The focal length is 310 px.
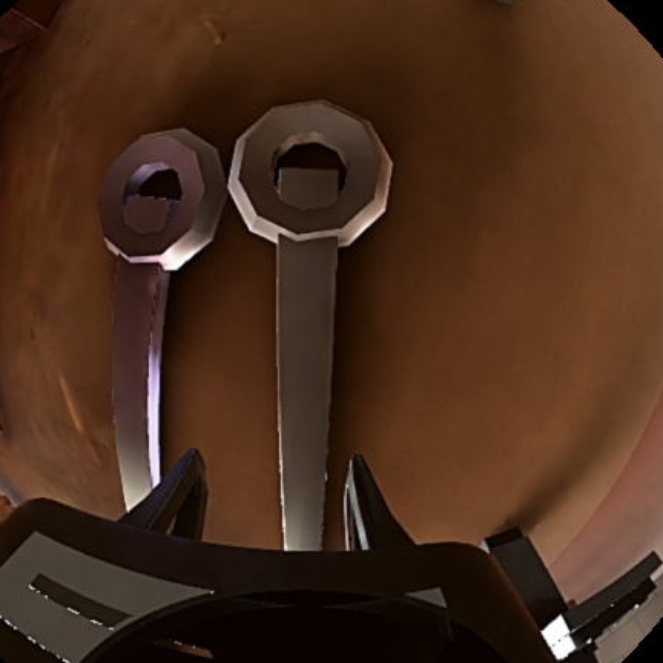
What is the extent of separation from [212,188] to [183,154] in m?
0.022

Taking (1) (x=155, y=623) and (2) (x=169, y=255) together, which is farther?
(2) (x=169, y=255)

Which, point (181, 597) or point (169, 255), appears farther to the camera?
point (169, 255)

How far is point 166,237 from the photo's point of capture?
0.384 feet

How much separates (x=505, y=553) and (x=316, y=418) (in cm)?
21.8

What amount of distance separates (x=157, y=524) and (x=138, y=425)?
0.092 meters

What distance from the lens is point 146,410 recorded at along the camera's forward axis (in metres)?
0.141

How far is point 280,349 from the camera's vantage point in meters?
0.135

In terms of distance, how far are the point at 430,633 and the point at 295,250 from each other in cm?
12.5

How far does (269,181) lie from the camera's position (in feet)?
0.379

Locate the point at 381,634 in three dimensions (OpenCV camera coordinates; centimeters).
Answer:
(0.4, 2.4, 1.6)

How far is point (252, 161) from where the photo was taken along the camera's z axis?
0.111 m

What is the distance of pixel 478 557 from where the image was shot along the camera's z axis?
14 mm

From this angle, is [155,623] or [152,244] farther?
[152,244]

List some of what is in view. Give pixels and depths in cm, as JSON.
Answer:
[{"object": "spanner", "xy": [329, 217], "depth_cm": 11.9}]

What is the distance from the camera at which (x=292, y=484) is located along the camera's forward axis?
6.14 inches

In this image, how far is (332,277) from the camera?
12.8 centimetres

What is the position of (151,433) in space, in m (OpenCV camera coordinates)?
(-0.103, 0.058, 0.148)
